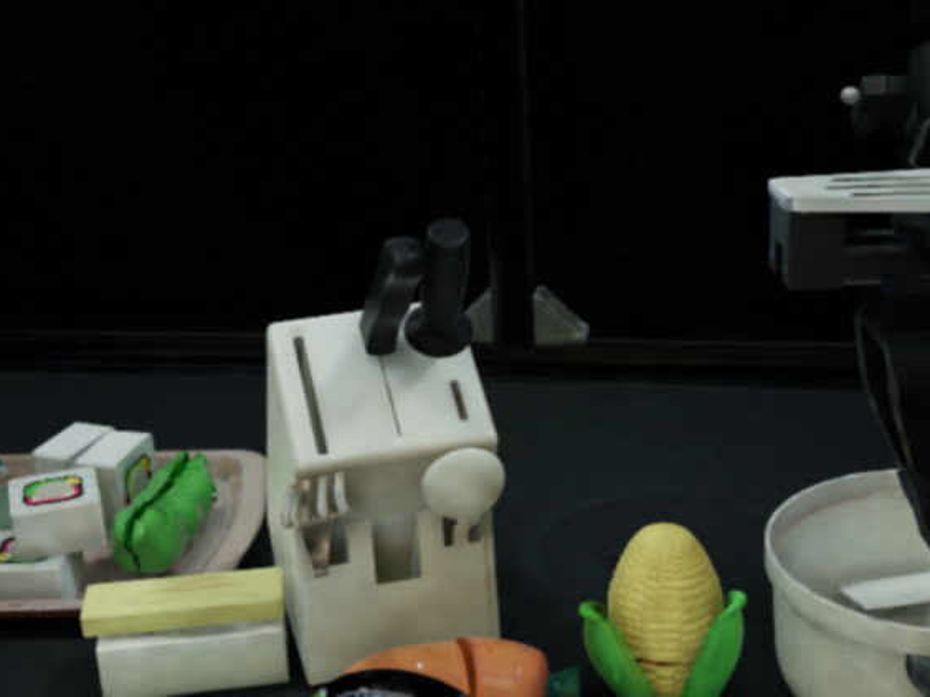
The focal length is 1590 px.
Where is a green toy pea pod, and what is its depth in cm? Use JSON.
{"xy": [162, 522], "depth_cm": 66.3}
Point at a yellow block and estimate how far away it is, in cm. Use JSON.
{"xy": [146, 606], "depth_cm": 59.0}
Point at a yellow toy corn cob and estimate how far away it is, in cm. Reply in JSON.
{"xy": [674, 676], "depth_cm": 52.9}
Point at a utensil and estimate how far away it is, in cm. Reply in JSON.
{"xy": [322, 526], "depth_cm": 55.7}
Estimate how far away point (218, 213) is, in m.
0.885
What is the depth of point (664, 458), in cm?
75.3
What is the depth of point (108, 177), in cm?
89.3
